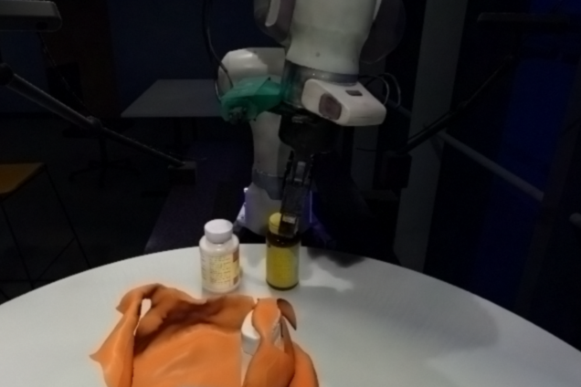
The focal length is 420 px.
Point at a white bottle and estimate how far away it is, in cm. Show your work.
Location: (218, 269)
Edge pixels: (200, 264), (239, 263)
Apparent size = √((239 − 200)² + (264 − 263)²) = 39 px
True size ≈ 5.5 cm
Depth = focal length × true size ÷ apparent size = 420 × 5.5 ÷ 39 = 59.2 cm
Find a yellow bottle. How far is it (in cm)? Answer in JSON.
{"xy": [279, 264], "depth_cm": 58.7}
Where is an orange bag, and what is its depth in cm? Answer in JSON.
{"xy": [174, 358], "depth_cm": 47.7}
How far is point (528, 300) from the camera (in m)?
1.279
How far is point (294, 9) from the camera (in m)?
0.488
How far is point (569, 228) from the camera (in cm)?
118.4
